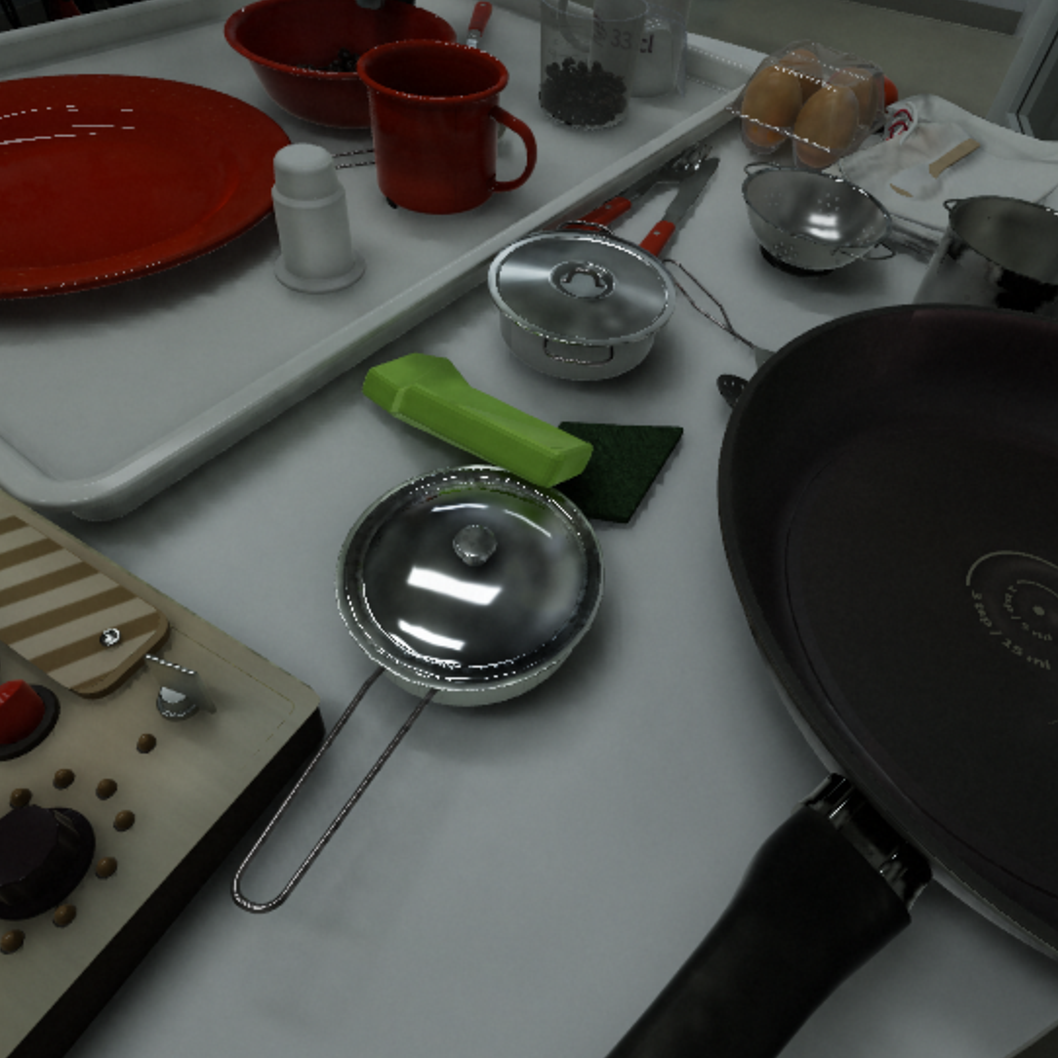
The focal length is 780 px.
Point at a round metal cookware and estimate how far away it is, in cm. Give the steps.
Pixel: (479, 613)
Endpoints: (344, 576), (601, 576)
Size in pixels = 601 - 344 = 257 px
True size ~ 9.5 cm
Distance = focal length * true size / size in pixels = 780 * 9.5 / 257 = 28.8 cm
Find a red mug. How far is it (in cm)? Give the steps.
Pixel: (432, 174)
Endpoints: (435, 41), (465, 212)
Size in pixels = sqrt((465 - 435)**2 + (212 - 41)**2) = 174 px
True size ~ 11.3 cm
Distance = focal length * true size / size in pixels = 780 * 11.3 / 174 = 50.7 cm
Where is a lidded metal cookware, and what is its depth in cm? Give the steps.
Pixel: (621, 287)
Endpoints: (488, 278), (674, 301)
Size in pixels = sqrt((674 - 488)**2 + (301 - 278)**2) = 187 px
True size ~ 9.8 cm
Distance = focal length * true size / size in pixels = 780 * 9.8 / 187 = 40.9 cm
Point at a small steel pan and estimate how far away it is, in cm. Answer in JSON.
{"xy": [451, 693], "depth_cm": 27.2}
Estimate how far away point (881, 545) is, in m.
0.35
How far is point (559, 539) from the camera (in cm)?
30.6
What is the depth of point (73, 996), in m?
0.20
